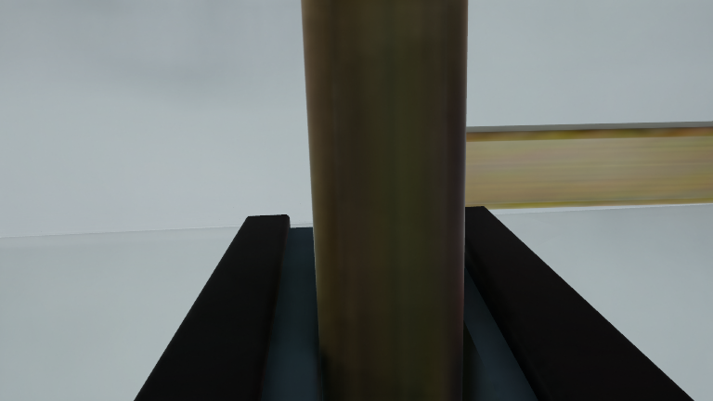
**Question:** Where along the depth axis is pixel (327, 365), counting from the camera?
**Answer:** 4.2 centimetres

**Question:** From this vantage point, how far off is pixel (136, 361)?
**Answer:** 46.4 centimetres

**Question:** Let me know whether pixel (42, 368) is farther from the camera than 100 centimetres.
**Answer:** no

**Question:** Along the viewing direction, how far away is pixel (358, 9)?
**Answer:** 3.5 centimetres

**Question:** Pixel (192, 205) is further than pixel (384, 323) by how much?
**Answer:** 42.8 centimetres

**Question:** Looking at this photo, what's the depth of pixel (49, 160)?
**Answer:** 40.6 centimetres

